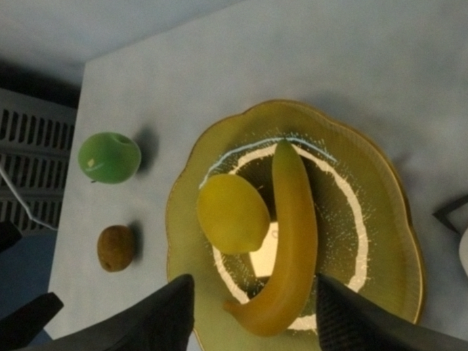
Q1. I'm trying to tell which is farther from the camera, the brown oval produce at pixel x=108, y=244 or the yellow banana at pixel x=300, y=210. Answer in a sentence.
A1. That would be the brown oval produce.

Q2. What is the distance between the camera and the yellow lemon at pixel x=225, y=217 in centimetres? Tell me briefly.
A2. Roughly 20.8 cm from the viewpoint.

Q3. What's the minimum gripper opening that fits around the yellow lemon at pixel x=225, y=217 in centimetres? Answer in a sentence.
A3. It's about 6.5 cm across.

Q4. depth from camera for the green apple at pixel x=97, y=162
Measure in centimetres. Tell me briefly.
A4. Depth: 32.8 cm.

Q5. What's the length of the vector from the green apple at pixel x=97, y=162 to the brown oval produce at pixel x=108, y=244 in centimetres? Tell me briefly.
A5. Around 11.3 cm, point to point.

